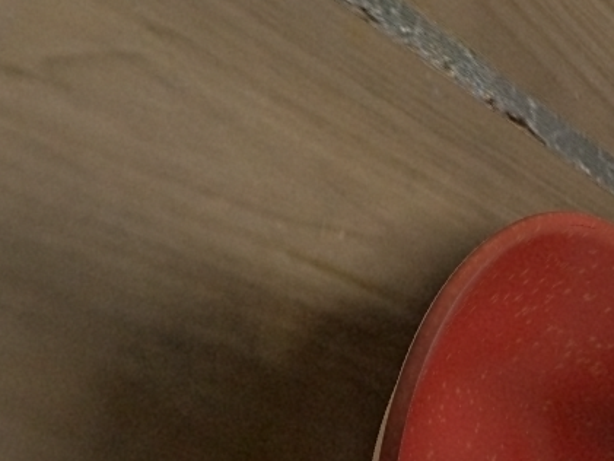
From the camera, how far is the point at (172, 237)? 17.4 centimetres.
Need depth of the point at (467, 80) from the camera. 25.4 centimetres.
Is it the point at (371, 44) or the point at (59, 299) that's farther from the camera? The point at (371, 44).
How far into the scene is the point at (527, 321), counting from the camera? 21.6 centimetres.
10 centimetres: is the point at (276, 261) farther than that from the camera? Yep.
